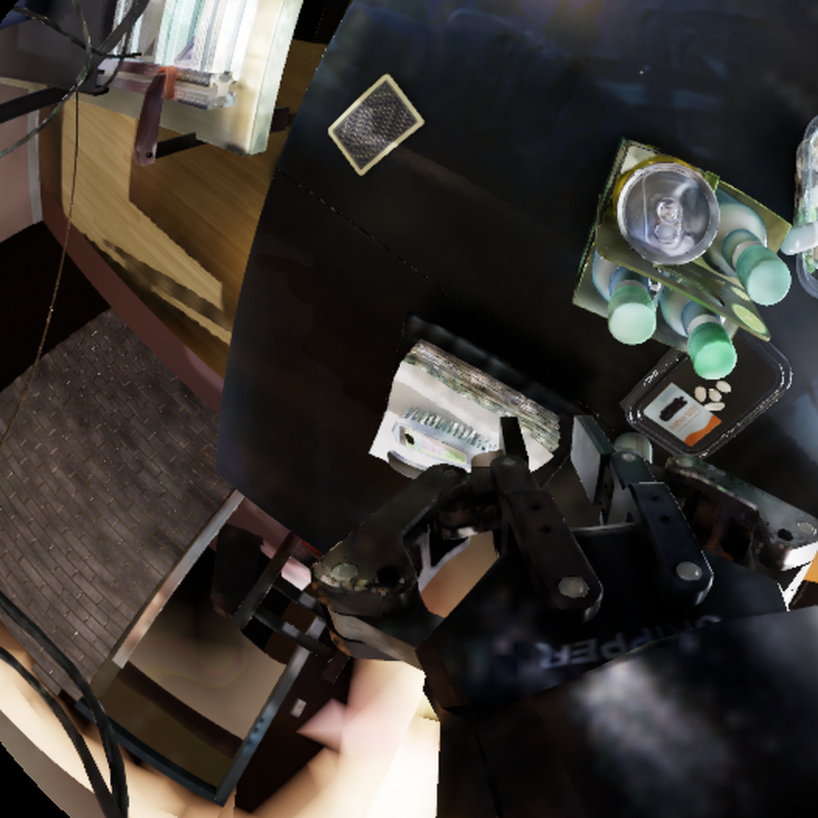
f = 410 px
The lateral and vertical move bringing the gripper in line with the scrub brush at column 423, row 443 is 74 mm left and 105 mm down.
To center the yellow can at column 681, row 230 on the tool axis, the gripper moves 75 mm right and 93 mm up.
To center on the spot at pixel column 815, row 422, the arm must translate right.
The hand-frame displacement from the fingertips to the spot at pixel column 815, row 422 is 367 mm right, 74 mm down and 154 mm forward.
